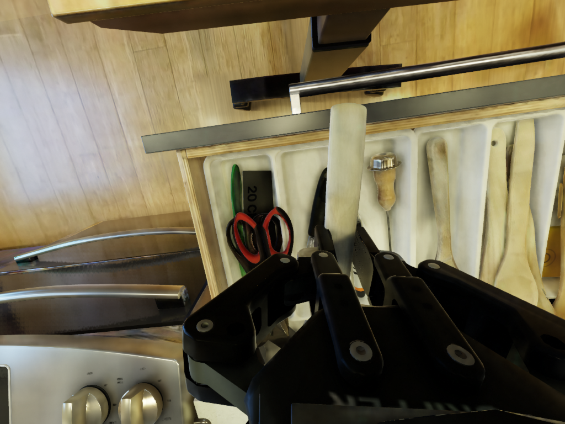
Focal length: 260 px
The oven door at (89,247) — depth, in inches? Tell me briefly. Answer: The z-distance from the camera to the oven door at (89,247) is 33.2 inches.
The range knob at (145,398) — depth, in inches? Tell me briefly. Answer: The z-distance from the camera to the range knob at (145,398) is 12.0 inches.
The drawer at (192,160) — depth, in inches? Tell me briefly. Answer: The z-distance from the camera to the drawer at (192,160) is 13.0 inches.
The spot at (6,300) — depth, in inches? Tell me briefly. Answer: The z-distance from the camera to the spot at (6,300) is 18.1 inches.
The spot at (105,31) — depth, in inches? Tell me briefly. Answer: The z-distance from the camera to the spot at (105,31) is 40.0 inches.
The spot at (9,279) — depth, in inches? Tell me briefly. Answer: The z-distance from the camera to the spot at (9,279) is 27.3 inches.
